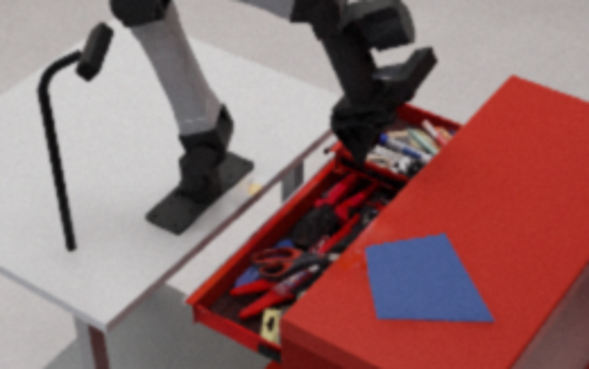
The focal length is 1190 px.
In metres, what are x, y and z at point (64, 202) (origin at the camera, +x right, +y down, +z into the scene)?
(-0.331, 0.026, 1.704)

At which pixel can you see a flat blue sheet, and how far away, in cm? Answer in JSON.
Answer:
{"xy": [404, 293], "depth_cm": 146.6}

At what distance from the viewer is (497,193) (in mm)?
1608

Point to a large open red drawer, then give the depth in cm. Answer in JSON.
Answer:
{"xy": [214, 295], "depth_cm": 167.1}

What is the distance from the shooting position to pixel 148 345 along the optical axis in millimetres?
2520

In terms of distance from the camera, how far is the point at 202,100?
5.650 feet

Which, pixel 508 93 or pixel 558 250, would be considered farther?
pixel 508 93

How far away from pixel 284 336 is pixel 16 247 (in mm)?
521

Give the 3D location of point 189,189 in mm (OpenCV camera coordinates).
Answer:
(-162, 7, 1828)

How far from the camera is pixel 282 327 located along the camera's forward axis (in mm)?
1448

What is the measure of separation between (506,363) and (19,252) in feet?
2.513

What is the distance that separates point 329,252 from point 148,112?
46.6 centimetres

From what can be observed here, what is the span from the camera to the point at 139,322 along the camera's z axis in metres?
2.570

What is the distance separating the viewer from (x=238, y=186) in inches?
73.83

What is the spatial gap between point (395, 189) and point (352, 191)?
92mm

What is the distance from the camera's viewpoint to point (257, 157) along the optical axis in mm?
1930

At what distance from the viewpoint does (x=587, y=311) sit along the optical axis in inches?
64.45
